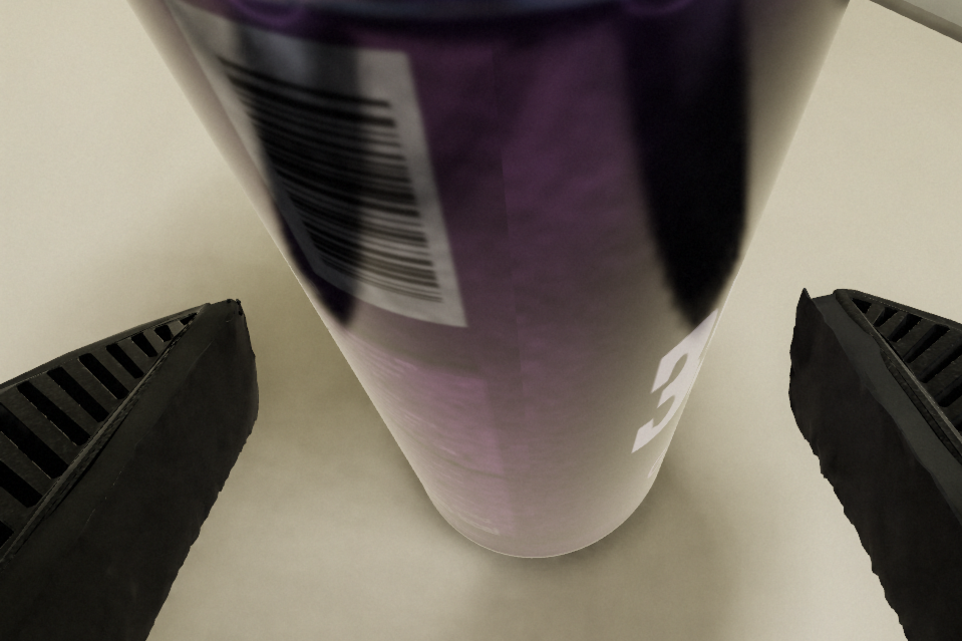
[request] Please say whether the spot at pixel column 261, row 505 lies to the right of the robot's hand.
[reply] No
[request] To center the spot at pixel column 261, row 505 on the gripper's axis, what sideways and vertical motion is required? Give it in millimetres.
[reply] 59 mm to the left, 53 mm down
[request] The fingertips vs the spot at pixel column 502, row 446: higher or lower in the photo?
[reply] Higher
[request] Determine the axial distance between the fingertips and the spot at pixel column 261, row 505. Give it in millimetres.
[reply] 18 mm
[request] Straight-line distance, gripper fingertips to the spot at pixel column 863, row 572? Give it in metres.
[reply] 0.090 m
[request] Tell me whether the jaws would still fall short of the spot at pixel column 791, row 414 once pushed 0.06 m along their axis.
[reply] No
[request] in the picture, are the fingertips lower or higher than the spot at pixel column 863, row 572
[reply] Higher
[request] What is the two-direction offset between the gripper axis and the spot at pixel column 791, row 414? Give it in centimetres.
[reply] 6.2 cm to the right, 3.7 cm down
